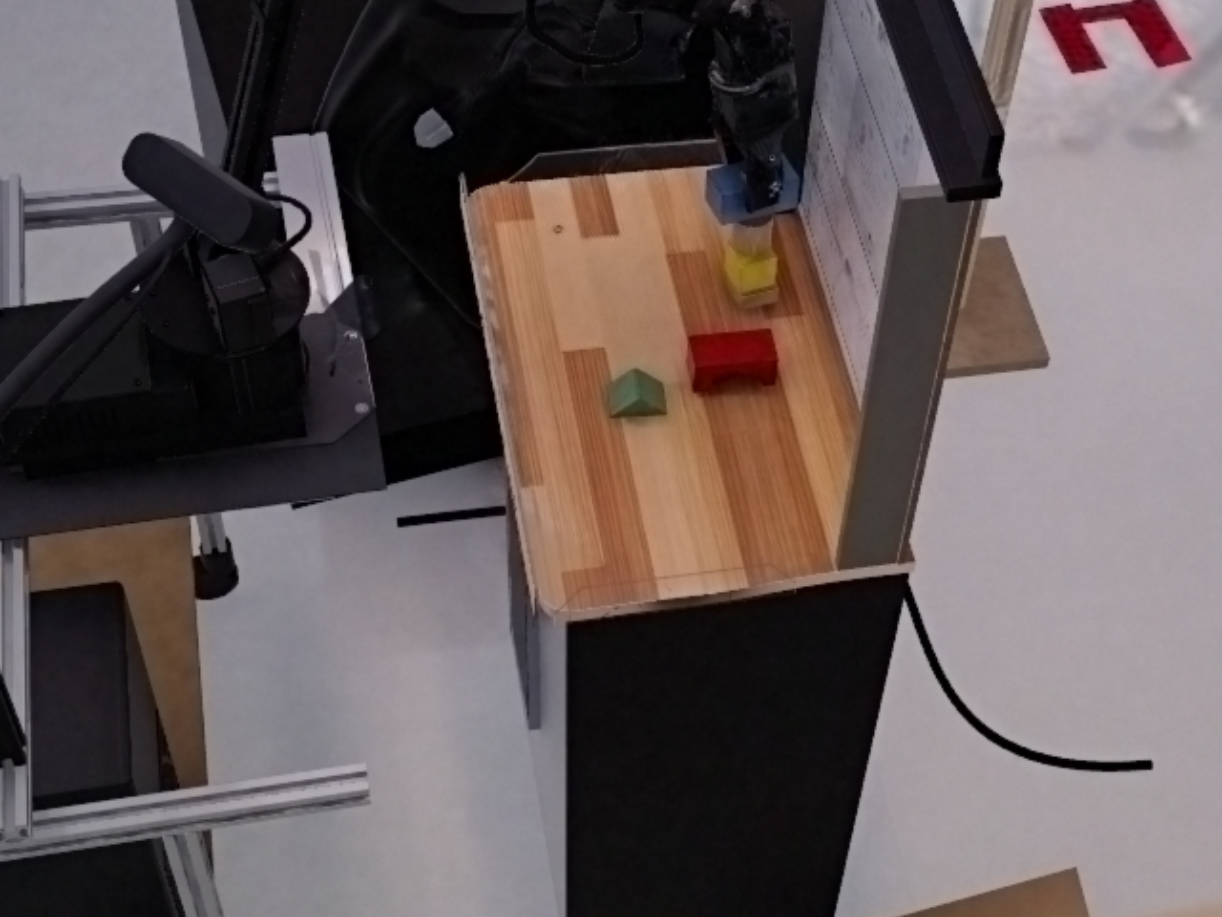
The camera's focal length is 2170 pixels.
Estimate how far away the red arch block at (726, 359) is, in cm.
155.0
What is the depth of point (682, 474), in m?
1.488
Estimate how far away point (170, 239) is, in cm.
110.0
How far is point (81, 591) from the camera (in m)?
1.453
